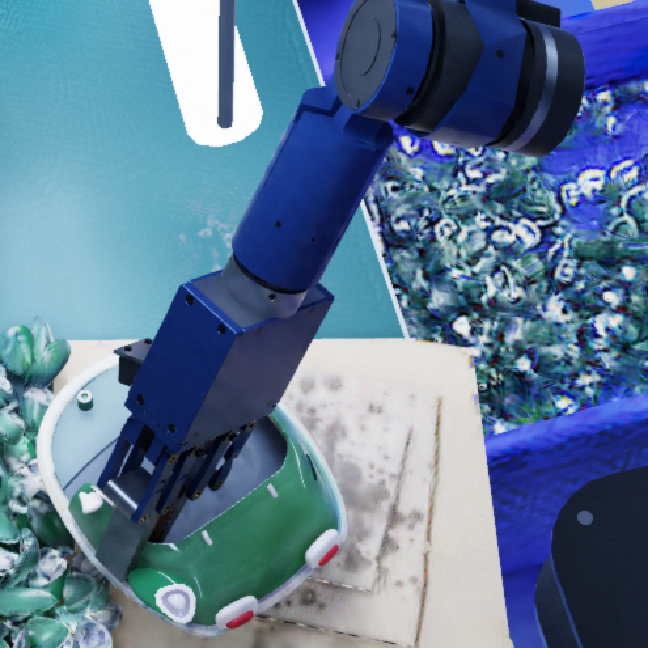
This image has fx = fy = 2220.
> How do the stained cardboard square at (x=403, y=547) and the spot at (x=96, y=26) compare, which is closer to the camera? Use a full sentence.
The stained cardboard square at (x=403, y=547) and the spot at (x=96, y=26) differ in depth, and the closer of them is the stained cardboard square at (x=403, y=547).
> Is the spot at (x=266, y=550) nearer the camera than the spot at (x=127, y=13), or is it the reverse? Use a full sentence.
Checking the spot at (x=266, y=550) against the spot at (x=127, y=13), the one with less depth is the spot at (x=266, y=550).
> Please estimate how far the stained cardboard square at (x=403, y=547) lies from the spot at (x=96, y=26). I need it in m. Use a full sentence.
In the real scene, the stained cardboard square at (x=403, y=547) and the spot at (x=96, y=26) are separated by 0.44 m, point to point.
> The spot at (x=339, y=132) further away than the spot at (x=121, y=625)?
nope
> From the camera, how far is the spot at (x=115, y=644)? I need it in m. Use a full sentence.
The spot at (x=115, y=644) lies at roughly 1.27 m from the camera.
